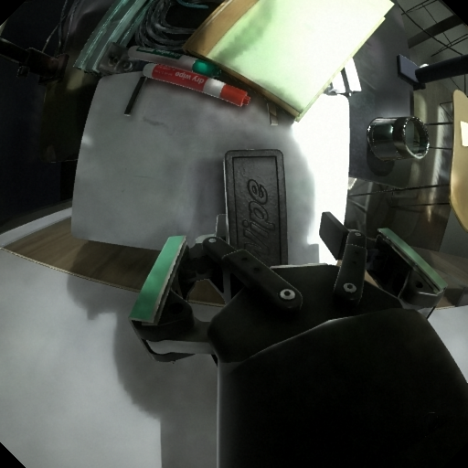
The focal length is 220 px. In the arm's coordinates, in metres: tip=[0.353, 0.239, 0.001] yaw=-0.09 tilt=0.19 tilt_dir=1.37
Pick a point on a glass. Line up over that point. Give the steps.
Glass: pixel (395, 130)
Going straight down, the gripper lands at: (272, 216)
Error right in the image ≈ 0.163 m
Error up in the image ≈ 0.094 m
Image right, in the arm's axes = (cos(yaw), sin(yaw)) = (cos(-0.09), sin(-0.09)) = (0.996, -0.090)
Image up, in the arm's axes = (-sin(yaw), cos(yaw)) = (0.090, 0.996)
Move = error right * image right + error up * image up = 0.163 * (0.996, -0.090) + 0.094 * (0.090, 0.996) = (0.171, 0.079) m
New position = tip + move = (0.353, 0.239) + (0.171, 0.079) = (0.524, 0.318) m
Distance to move = sqrt(0.171^2 + 0.079^2) = 0.188 m
Lined up before moving (within 0.02 m)? 0.188 >= 0.02, so no
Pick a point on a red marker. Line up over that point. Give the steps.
Red marker: pixel (202, 82)
Going straight down, the gripper lands at: (272, 216)
Error right in the image ≈ -0.057 m
Error up in the image ≈ 0.129 m
Image right, in the arm's axes = (cos(yaw), sin(yaw)) = (cos(-0.09), sin(-0.09)) = (0.996, -0.090)
Image up, in the arm's axes = (-sin(yaw), cos(yaw)) = (0.090, 0.996)
Move = error right * image right + error up * image up = -0.057 * (0.996, -0.090) + 0.129 * (0.090, 0.996) = (-0.045, 0.134) m
New position = tip + move = (0.353, 0.239) + (-0.045, 0.134) = (0.308, 0.373) m
Distance to move = sqrt((-0.045)^2 + 0.134^2) = 0.141 m
Lined up before moving (within 0.02 m)? 0.141 >= 0.02, so no
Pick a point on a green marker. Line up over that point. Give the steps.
Green marker: pixel (154, 54)
Going straight down, the gripper lands at: (272, 216)
Error right in the image ≈ -0.110 m
Error up in the image ≈ 0.180 m
Image right, in the arm's axes = (cos(yaw), sin(yaw)) = (cos(-0.09), sin(-0.09)) = (0.996, -0.090)
Image up, in the arm's axes = (-sin(yaw), cos(yaw)) = (0.090, 0.996)
Move = error right * image right + error up * image up = -0.110 * (0.996, -0.090) + 0.180 * (0.090, 0.996) = (-0.093, 0.189) m
New position = tip + move = (0.353, 0.239) + (-0.093, 0.189) = (0.260, 0.428) m
Distance to move = sqrt((-0.093)^2 + 0.189^2) = 0.211 m
Lined up before moving (within 0.02 m)? 0.211 >= 0.02, so no
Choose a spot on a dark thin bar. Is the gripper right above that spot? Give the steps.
Dark thin bar: pixel (143, 79)
Going straight down, the gripper lands at: (272, 216)
Error right in the image ≈ -0.123 m
Error up in the image ≈ 0.153 m
Image right, in the arm's axes = (cos(yaw), sin(yaw)) = (cos(-0.09), sin(-0.09)) = (0.996, -0.090)
Image up, in the arm's axes = (-sin(yaw), cos(yaw)) = (0.090, 0.996)
Move = error right * image right + error up * image up = -0.123 * (0.996, -0.090) + 0.153 * (0.090, 0.996) = (-0.109, 0.163) m
New position = tip + move = (0.353, 0.239) + (-0.109, 0.163) = (0.244, 0.402) m
Distance to move = sqrt((-0.109)^2 + 0.163^2) = 0.196 m
Lined up (within 0.02 m)? 0.196 >= 0.02, so no
